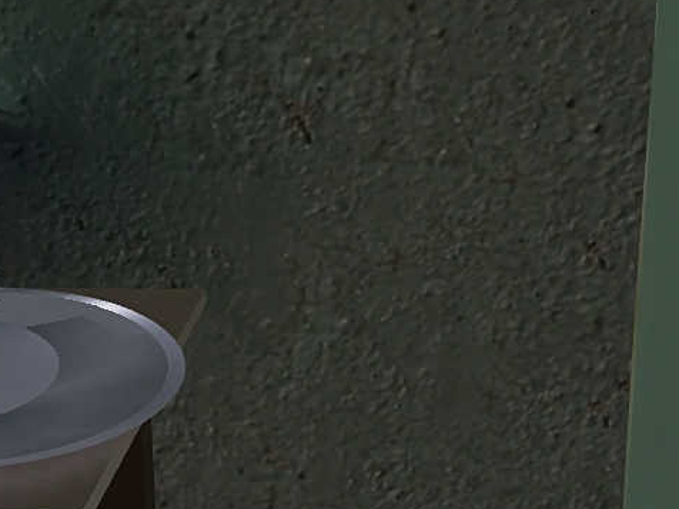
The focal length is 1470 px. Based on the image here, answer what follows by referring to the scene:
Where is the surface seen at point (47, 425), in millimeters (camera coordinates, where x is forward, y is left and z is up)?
(853, 171, -100)

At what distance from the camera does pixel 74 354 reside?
0.96 metres

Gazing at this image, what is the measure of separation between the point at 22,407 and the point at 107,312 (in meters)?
0.14

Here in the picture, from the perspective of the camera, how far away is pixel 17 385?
3.012ft

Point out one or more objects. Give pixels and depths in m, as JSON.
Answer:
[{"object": "silver round metal cookware", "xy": [20, 399], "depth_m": 0.896}]

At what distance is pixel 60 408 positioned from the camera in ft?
2.89

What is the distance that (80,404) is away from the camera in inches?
34.82

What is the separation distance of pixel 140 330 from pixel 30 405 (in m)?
0.12

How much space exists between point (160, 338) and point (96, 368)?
5.4cm

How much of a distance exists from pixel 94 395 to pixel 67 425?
4.8cm

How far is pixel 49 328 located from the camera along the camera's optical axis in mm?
1000

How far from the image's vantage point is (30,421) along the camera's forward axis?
33.90 inches

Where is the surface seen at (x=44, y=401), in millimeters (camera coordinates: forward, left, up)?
(893, 181, -90)

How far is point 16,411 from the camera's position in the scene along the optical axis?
2.882 ft

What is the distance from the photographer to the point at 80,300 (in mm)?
1032
